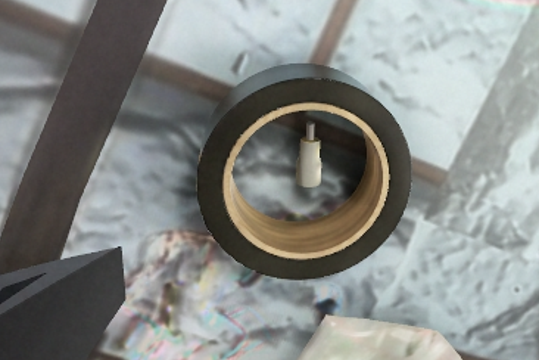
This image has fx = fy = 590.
What's the grasp width for the black insulating tape roll, in cm? Reply in plain English.
Answer: The true width of the black insulating tape roll is 5.7 centimetres.
